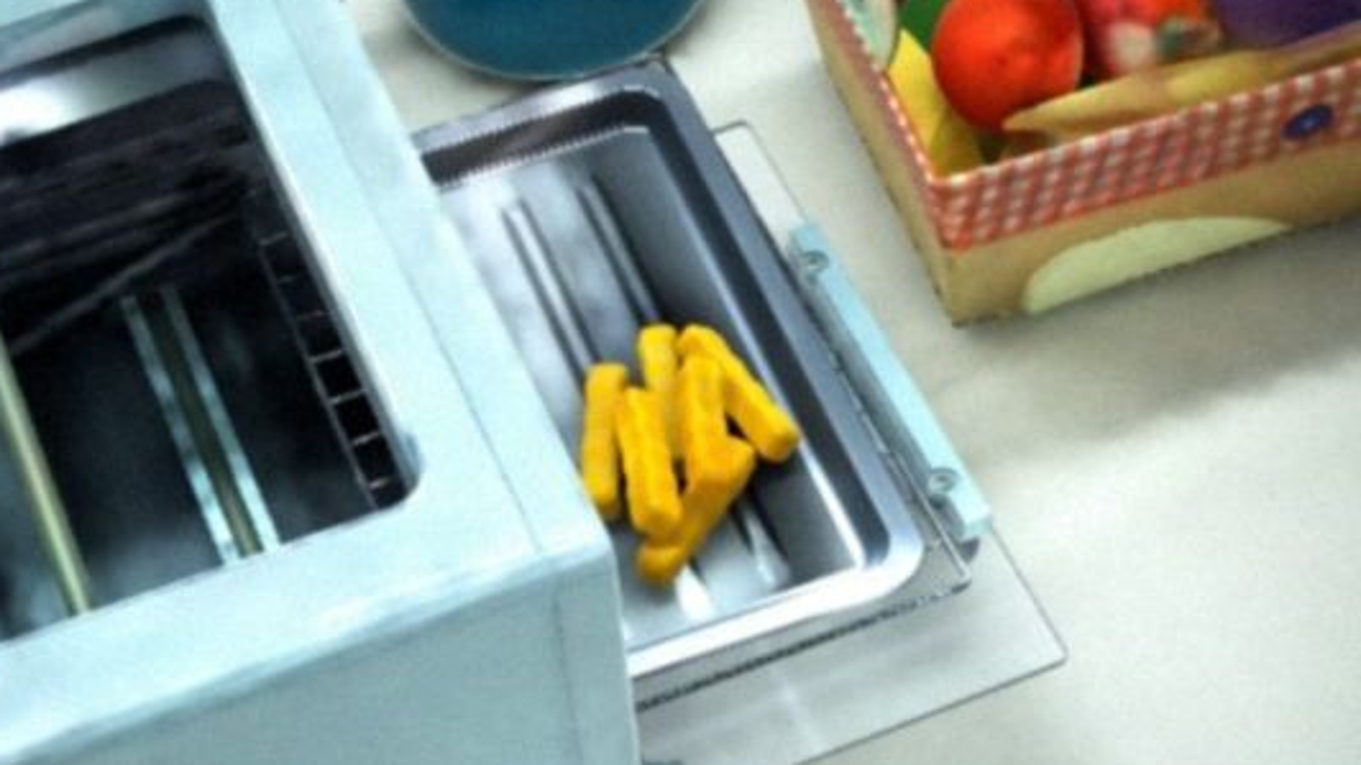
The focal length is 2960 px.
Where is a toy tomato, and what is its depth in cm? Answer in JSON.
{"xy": [978, 57], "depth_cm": 99.2}
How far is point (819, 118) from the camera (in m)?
1.079
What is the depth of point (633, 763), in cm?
80.5
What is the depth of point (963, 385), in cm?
100.2
